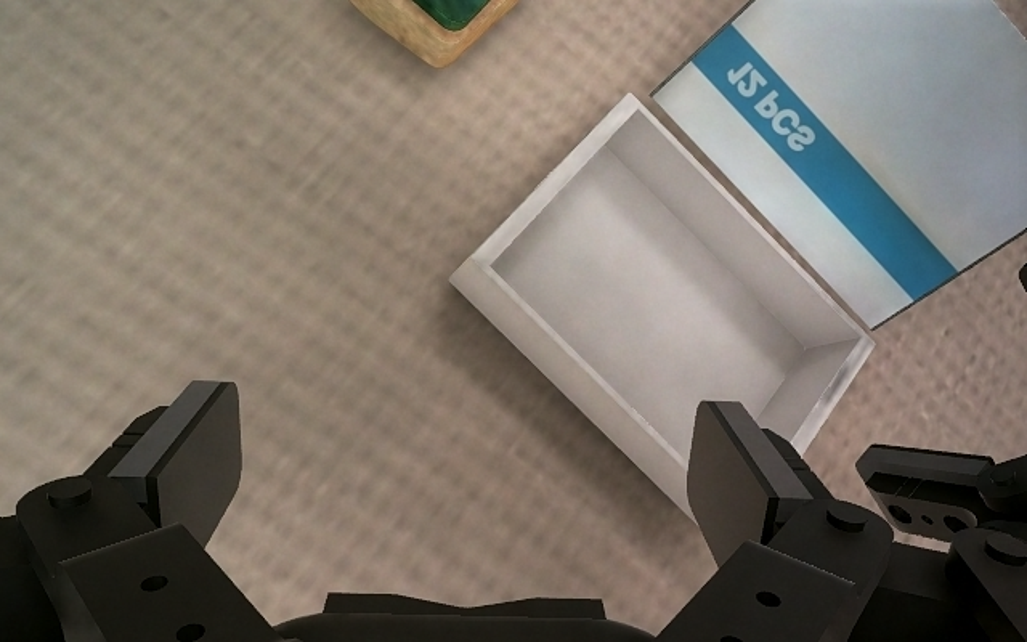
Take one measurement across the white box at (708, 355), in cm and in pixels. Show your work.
Physical size ≈ 13.6 cm
Edge pixels: (537, 184), (805, 452)
Size in pixels = √((805 − 537)² + (452 − 184)²) = 379 px
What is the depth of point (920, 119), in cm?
26.6
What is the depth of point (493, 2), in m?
0.291
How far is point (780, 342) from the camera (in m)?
0.327
